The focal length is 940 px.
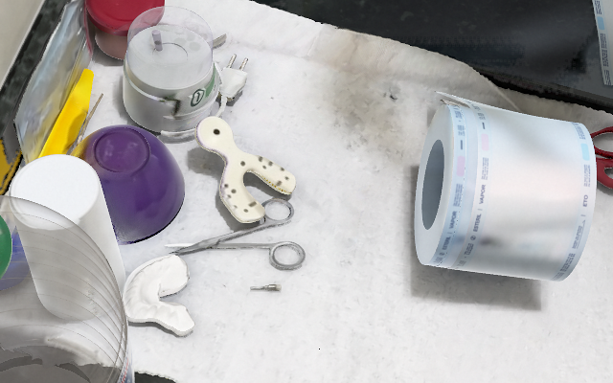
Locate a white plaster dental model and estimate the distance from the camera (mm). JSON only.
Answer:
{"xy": [172, 270], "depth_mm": 784}

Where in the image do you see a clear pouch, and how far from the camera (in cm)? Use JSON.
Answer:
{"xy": [57, 65], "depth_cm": 82.7}

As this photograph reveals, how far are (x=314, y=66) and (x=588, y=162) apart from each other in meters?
0.308

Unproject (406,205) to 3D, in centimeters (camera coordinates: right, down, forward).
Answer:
(9.1, 1.3, 85.5)

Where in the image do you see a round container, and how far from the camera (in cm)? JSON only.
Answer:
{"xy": [169, 110], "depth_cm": 84.0}

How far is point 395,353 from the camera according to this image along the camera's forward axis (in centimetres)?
77.6

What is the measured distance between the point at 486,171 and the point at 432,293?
13.9 centimetres

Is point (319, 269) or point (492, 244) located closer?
point (492, 244)

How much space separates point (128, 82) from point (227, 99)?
9.8cm

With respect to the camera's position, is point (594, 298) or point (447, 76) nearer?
point (594, 298)

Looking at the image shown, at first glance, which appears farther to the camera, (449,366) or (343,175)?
(343,175)

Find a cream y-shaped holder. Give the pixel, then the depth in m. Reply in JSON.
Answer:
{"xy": [243, 211], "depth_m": 0.808}

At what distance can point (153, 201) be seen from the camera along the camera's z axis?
31.21 inches

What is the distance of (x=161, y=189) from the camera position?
79.6cm

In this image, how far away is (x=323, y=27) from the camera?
0.933 metres

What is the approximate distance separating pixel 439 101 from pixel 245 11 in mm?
212

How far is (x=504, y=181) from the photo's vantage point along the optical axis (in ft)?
2.362

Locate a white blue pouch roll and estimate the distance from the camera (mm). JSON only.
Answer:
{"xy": [528, 173], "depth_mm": 723}

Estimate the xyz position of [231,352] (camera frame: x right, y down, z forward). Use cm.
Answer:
(-6.1, 13.1, 76.2)

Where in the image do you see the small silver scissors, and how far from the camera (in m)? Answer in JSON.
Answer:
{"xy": [206, 243], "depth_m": 0.807}

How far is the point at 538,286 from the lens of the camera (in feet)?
2.698

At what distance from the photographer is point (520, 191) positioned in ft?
2.364

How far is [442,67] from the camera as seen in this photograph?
926mm
